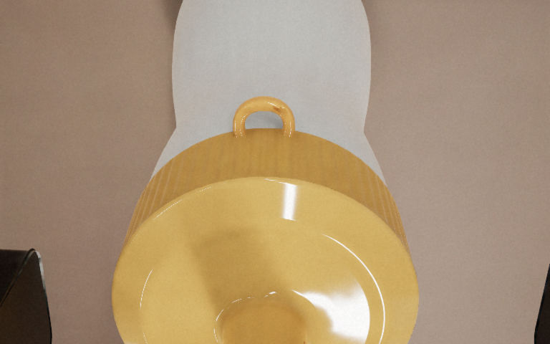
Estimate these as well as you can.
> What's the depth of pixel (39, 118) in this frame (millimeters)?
263 millimeters
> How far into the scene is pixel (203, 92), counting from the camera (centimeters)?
14.7 centimeters
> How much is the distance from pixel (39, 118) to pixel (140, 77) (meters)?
0.046 meters
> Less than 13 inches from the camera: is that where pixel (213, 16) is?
yes
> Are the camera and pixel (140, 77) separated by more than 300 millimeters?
no
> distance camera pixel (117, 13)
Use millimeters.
243 millimeters
